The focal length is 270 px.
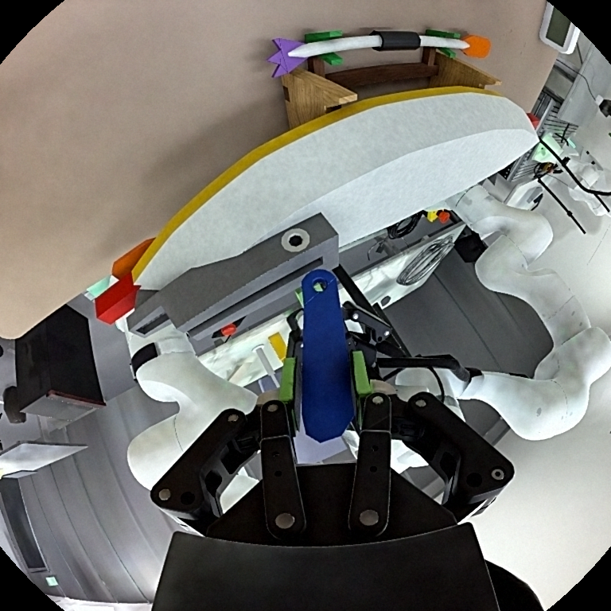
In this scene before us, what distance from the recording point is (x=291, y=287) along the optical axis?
8.12 inches

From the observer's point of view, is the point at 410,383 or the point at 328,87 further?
the point at 410,383

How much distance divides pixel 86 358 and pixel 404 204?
5.688 ft

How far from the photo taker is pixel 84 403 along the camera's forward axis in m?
1.007

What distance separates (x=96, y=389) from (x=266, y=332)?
1.179 meters

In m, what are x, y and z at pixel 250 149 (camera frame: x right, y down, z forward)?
(-0.060, -0.170, 0.254)

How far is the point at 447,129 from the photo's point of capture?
0.563 feet

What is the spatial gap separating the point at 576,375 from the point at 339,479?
0.564 metres

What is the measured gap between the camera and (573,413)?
0.275 meters

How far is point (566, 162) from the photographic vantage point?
0.788m

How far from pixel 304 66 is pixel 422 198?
18.1 centimetres

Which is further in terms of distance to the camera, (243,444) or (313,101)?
(313,101)

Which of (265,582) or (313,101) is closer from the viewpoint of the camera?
(265,582)

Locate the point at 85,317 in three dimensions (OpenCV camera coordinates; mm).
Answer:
(-1453, 76, 1354)

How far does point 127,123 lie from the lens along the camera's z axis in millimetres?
157

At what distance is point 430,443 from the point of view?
10.5cm

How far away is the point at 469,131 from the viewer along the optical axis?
0.574 feet
